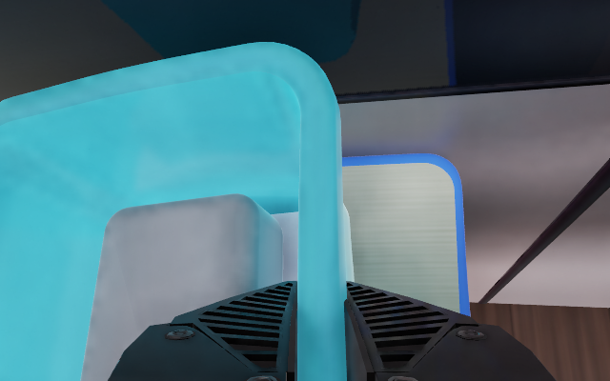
### Which object has the greater depth, point <132, 127> or point <461, 156>?
point <461, 156>

### Depth to point <373, 6>, please. In cm, please. Roughly is fine. Digits only.
15

### How far does point <595, 120> lie from the point of view of this shot? In cm, please. Roughly is fine. Digits only.
21

### please estimate depth for point <277, 159>
In cm, please. Roughly is fine. Digits only.
19

### What depth would a depth sensor at the camera report for point <235, 158>? In cm, please. Roughly is fine. Digits only.
19

### Checking: how far is point <536, 263> from my camera right now? In cm, please. Roughly is fine. Digits only.
51

